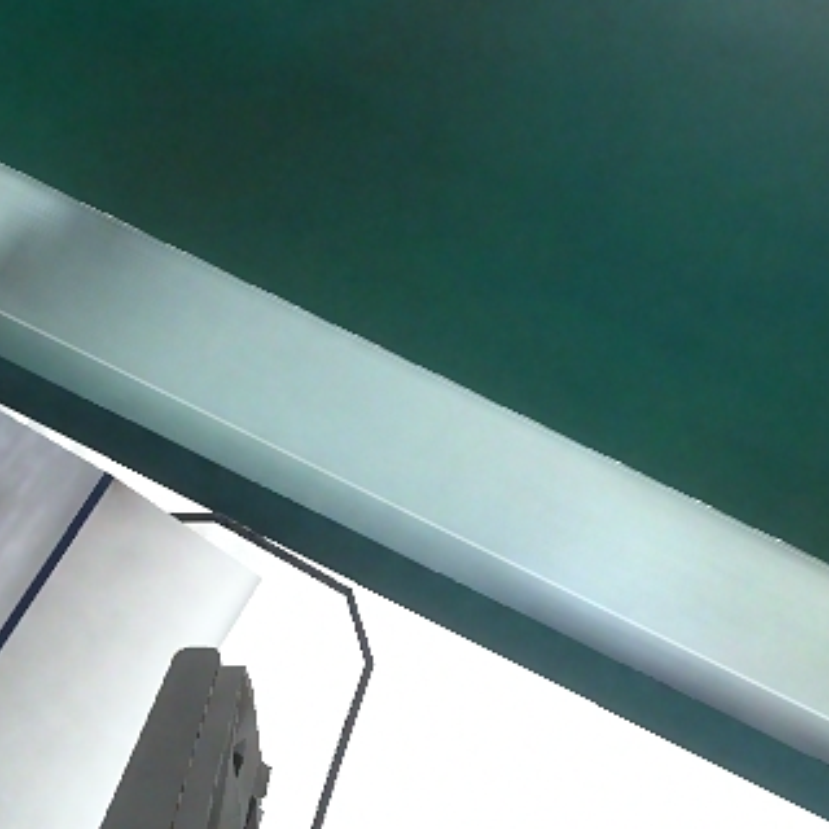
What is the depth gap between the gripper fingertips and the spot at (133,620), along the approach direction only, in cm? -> The spot at (133,620) is 9.5 cm ahead.
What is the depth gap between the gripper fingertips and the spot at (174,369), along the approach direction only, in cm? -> The spot at (174,369) is 20.6 cm ahead.
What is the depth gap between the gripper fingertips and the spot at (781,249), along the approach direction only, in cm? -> The spot at (781,249) is 24.1 cm ahead.
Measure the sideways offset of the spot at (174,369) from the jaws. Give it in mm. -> From here, 99 mm left.
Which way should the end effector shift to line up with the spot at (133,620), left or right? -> Pretty sure it's left.
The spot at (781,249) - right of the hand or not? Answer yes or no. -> Yes
